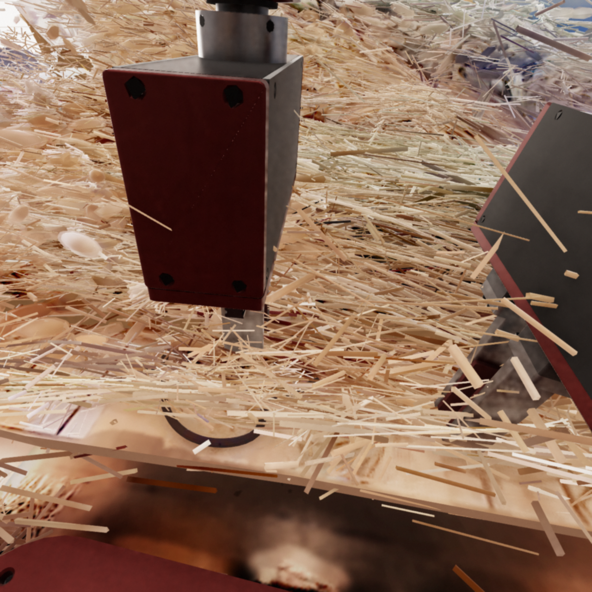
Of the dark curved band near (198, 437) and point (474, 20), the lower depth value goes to the dark curved band near (198, 437).
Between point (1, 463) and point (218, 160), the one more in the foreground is point (218, 160).
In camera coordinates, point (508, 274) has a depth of 17.4 centimetres.
